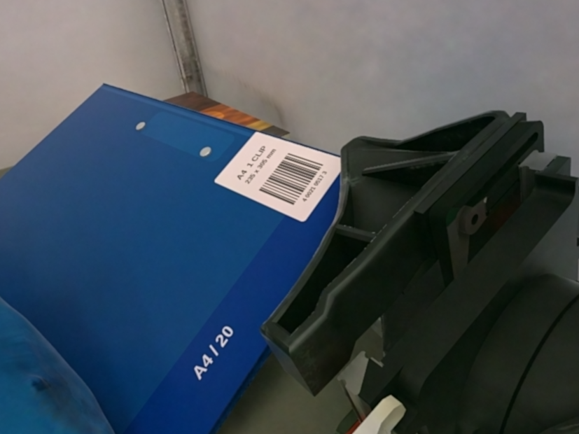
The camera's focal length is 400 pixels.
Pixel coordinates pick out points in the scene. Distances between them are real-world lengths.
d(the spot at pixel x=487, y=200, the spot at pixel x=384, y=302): 4 centimeters
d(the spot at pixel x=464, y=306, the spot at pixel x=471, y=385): 2 centimeters
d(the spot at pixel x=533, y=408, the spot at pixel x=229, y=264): 15 centimeters
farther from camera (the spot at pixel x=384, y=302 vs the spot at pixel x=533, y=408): The spot at pixel x=384, y=302
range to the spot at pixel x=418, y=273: 12 centimeters
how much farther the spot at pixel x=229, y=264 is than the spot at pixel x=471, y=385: 11 centimeters
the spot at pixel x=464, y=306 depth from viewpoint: 10 centimeters
